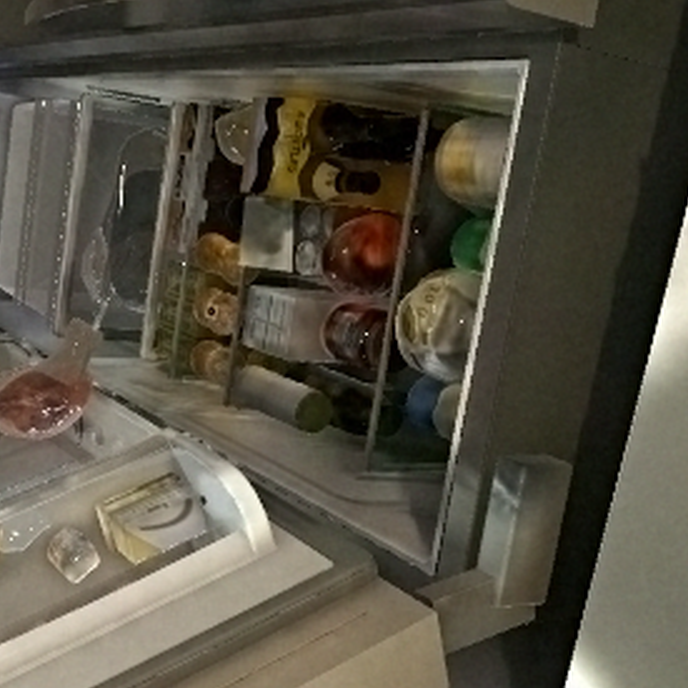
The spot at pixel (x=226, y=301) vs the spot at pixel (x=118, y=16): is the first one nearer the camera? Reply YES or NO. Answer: NO
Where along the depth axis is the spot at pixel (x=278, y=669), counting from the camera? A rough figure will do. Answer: 0.9 metres
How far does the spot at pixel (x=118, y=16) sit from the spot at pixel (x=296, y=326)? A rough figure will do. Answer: 0.4 metres
